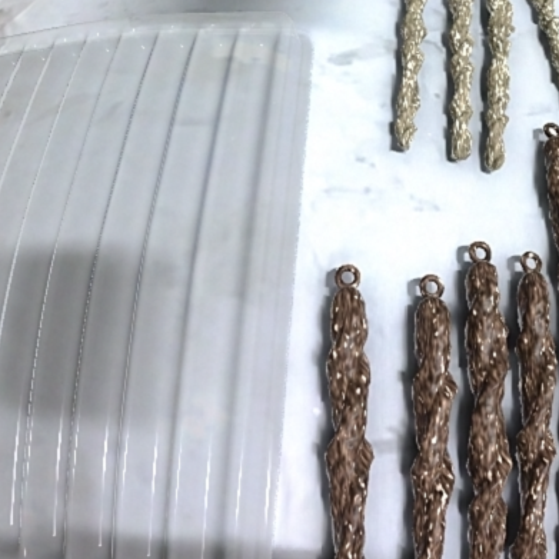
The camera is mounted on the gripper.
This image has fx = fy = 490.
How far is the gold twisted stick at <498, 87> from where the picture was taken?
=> Approximately 147 millimetres.
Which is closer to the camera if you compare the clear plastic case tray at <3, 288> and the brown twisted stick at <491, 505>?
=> The brown twisted stick.
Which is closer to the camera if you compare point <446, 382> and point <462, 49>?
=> Point <446, 382>.
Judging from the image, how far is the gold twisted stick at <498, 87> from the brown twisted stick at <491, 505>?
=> Approximately 132 millimetres.
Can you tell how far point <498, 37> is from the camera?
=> Approximately 155 millimetres.
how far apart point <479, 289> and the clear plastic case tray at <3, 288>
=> Approximately 137 millimetres.
